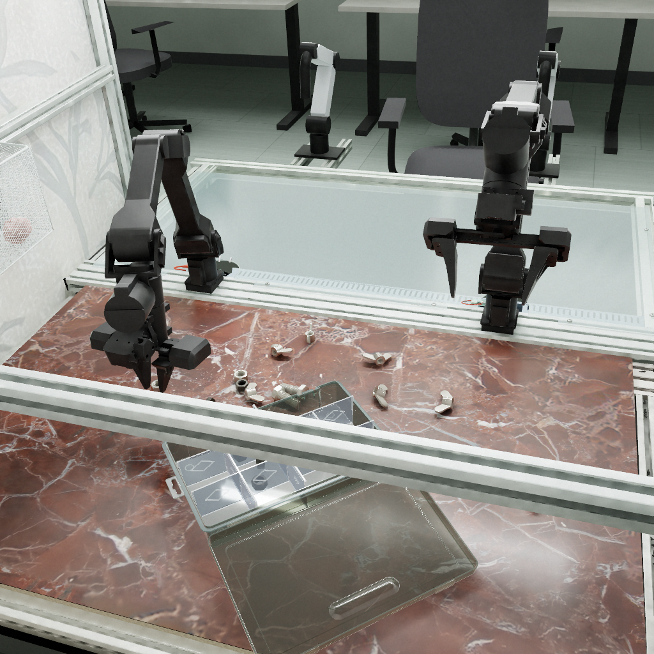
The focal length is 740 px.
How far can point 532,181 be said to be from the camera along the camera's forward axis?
259.5cm

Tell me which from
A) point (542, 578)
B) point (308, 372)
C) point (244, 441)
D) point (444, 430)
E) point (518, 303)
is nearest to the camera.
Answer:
point (244, 441)

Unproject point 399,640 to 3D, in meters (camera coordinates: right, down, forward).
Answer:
(0.085, 0.370, 0.871)

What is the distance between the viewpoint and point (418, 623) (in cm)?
88.8

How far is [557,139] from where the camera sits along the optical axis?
8.534 feet

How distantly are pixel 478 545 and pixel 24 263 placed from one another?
3.388 feet

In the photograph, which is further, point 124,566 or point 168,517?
point 168,517

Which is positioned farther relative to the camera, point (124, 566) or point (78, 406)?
point (124, 566)

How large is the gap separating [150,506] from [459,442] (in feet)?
1.544

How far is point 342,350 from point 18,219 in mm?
621

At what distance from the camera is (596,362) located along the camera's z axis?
1.289 m

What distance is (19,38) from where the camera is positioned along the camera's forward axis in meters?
1.383

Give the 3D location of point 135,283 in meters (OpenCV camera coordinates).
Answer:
(-0.268, -0.061, 1.034)

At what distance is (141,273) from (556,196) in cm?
120.6

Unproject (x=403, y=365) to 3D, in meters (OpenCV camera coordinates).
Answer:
(0.135, 0.068, 1.305)

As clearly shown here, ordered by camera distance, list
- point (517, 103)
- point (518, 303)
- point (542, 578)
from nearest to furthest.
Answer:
point (542, 578) < point (517, 103) < point (518, 303)

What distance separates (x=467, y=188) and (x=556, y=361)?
2.491ft

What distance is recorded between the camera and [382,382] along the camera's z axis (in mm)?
1269

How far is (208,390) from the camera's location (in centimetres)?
127.1

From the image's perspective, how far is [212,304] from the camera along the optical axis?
1496 millimetres

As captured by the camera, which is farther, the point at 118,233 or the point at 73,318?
the point at 73,318

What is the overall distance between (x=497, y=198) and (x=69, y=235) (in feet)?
3.417

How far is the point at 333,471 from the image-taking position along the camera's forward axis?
0.597 meters
